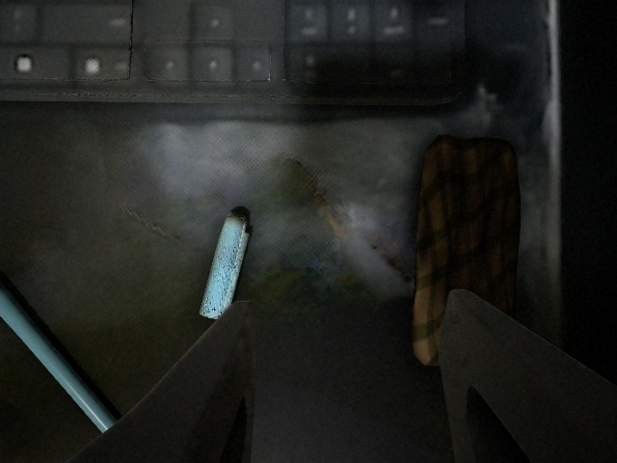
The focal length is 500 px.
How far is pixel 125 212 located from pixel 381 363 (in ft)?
0.471

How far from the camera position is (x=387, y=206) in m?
0.241

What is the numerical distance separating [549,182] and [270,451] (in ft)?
0.611

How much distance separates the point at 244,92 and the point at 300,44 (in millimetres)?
34

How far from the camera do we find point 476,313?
0.067 metres

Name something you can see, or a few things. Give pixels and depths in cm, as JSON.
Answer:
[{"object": "light blue pen cap", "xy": [221, 273], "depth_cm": 22.8}]

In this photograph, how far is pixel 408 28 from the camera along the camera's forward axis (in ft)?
0.756

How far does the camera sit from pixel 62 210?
0.795 ft

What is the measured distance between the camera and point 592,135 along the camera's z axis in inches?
8.55

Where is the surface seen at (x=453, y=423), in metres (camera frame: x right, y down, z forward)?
(0.022, 0.029, 0.076)

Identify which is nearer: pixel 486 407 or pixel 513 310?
pixel 486 407

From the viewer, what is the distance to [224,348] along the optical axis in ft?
0.202

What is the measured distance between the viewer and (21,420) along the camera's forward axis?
0.237 meters

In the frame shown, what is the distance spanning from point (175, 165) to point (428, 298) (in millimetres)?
136

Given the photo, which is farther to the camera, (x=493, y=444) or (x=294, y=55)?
(x=294, y=55)

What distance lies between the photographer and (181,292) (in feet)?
0.787

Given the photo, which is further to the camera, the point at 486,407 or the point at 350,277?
the point at 350,277

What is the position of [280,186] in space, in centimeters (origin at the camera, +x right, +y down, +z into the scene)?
(-1.4, -2.2, 24.2)
